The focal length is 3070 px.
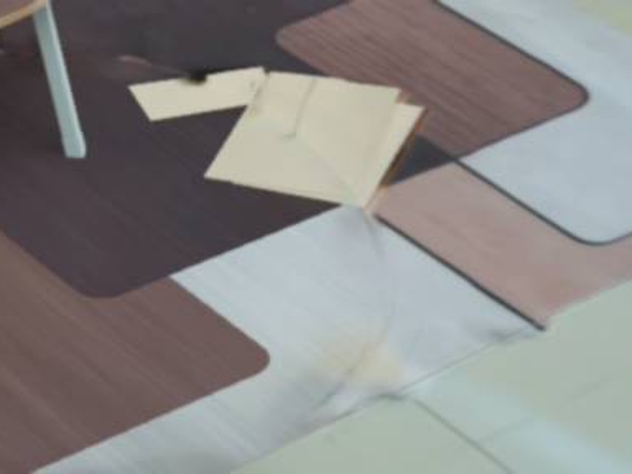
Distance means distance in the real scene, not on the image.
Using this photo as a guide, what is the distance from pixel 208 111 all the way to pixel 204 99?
0.03 metres

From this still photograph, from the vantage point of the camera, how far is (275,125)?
4.42 m

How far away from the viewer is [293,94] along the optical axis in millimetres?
4496

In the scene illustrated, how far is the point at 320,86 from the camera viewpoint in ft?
14.83

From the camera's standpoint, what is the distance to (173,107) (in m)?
4.47

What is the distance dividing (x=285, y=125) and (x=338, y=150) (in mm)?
99

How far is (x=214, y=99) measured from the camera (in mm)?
4488

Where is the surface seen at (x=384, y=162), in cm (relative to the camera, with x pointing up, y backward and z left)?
(10.6, -435.1, -9.7)

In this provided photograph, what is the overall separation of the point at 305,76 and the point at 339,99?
0.265 ft

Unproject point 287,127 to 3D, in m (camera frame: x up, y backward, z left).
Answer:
(0.157, -4.419, 0.041)

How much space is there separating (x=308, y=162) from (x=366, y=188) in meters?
0.10

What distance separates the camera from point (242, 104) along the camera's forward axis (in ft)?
14.69

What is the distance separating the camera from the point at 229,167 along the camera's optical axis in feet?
14.20

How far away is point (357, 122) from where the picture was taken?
14.555ft
